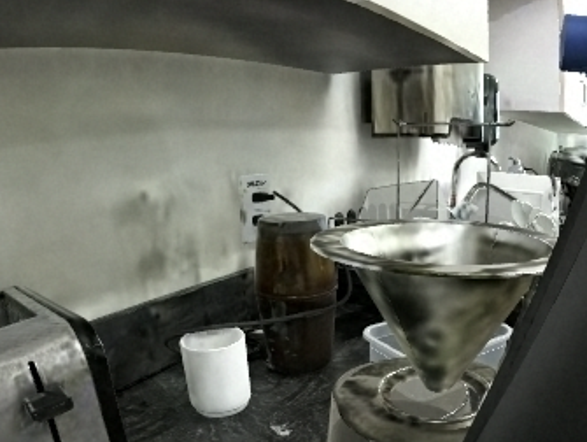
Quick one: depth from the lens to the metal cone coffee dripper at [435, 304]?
Somewhere near 17.5 cm.

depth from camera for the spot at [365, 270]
Depth: 19.0 cm.

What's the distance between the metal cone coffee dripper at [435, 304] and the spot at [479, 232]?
Best guess: 8.6 cm.

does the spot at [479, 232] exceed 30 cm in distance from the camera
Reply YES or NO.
NO.

